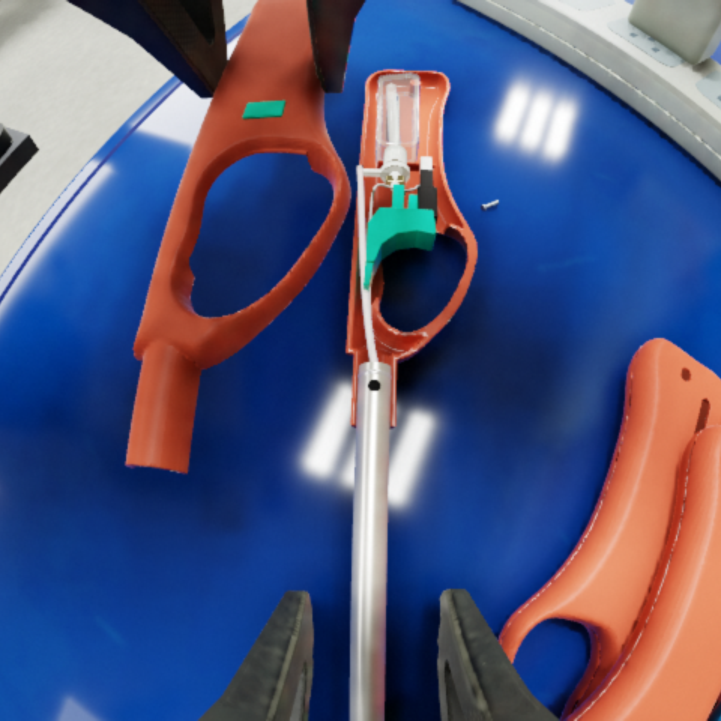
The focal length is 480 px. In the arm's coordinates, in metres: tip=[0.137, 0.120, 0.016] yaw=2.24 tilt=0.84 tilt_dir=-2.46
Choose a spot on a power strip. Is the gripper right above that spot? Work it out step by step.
Power strip: at (718, 105)
Spot straight below the gripper: (375, 600)
Offset right in the image ≈ 0.154 m
Offset up in the image ≈ 0.188 m
Image right, in the arm's axes = (cos(yaw), sin(yaw)) = (cos(2.24), sin(2.24)) = (-0.620, 0.784)
Image up, in the arm's axes = (-sin(yaw), cos(yaw)) = (-0.784, -0.620)
Move = offset right * image right + offset up * image up = 0.154 * (-0.620, 0.784) + 0.188 * (-0.784, -0.620) = (-0.243, 0.004) m
Target = tip + move = (0.137, 0.120) + (-0.243, 0.004) = (-0.106, 0.124) m
Length of the move = sqrt((-0.243)^2 + 0.004^2) = 0.243 m
Lined up (within 0.02 m)? 0.243 >= 0.02, so no
